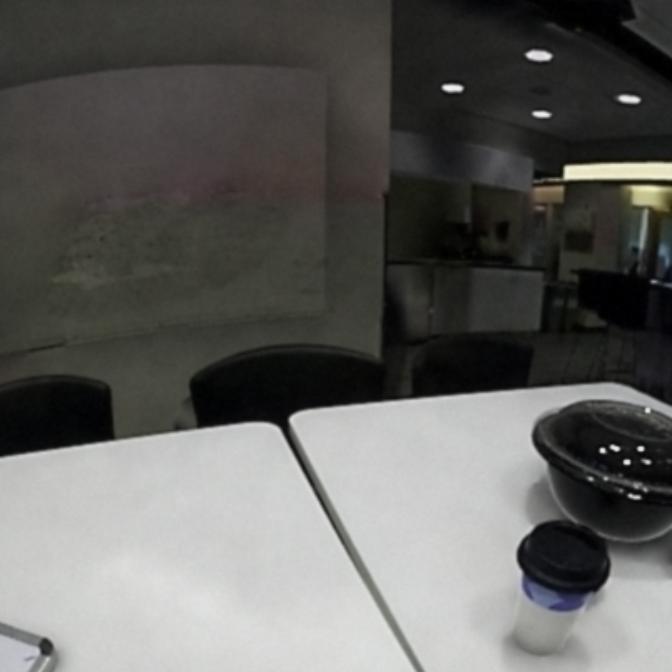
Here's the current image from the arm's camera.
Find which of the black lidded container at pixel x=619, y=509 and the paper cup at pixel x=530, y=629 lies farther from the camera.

the black lidded container

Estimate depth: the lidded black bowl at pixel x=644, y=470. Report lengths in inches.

roughly 15.6 inches

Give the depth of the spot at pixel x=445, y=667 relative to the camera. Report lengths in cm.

roughly 29.6 centimeters

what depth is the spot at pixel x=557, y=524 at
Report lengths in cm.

roughly 32.5 centimeters

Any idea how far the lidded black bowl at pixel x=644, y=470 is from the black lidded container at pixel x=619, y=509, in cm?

roughly 5.4 centimeters

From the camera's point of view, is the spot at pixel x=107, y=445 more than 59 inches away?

no

